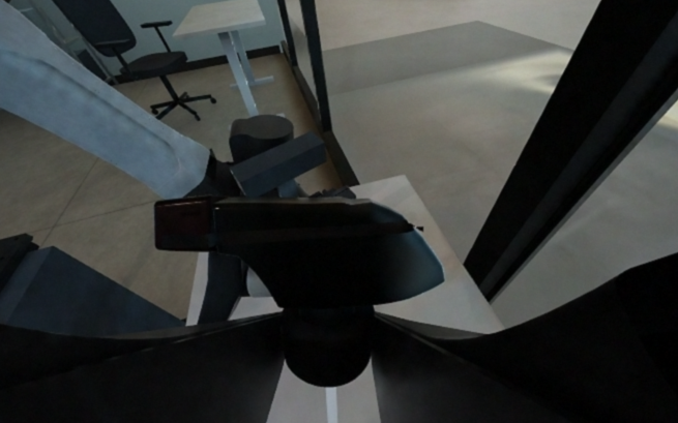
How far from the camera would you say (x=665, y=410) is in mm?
10

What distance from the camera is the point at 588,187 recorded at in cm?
24.8

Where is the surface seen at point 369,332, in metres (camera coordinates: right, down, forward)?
(0.009, 0.038, 0.078)

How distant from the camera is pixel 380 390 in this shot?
2.76 inches

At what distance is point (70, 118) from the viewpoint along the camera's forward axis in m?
0.220

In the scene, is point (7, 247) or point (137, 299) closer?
point (7, 247)

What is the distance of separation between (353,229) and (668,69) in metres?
0.276

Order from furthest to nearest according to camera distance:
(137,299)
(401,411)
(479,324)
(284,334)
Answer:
(137,299)
(479,324)
(284,334)
(401,411)

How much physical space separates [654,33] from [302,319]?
10.48 inches

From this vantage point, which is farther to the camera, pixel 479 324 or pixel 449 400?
pixel 479 324

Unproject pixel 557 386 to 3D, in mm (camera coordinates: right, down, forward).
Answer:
(13, 11, 15)

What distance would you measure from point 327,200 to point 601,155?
0.980 feet

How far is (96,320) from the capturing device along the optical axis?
18.51 inches

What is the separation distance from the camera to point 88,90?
0.220 metres

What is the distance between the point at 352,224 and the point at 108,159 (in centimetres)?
29.8

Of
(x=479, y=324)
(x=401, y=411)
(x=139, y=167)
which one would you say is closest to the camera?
(x=401, y=411)

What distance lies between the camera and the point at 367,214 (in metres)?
0.072

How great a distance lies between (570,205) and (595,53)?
15.6 cm

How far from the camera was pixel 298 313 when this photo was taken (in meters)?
0.084

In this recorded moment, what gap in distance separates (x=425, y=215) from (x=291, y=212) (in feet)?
1.335

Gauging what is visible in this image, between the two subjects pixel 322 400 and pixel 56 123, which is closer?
pixel 56 123

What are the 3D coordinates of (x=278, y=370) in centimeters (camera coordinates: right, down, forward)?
(-2.0, 5.2, 8.2)

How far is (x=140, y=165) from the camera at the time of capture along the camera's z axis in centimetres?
26.2
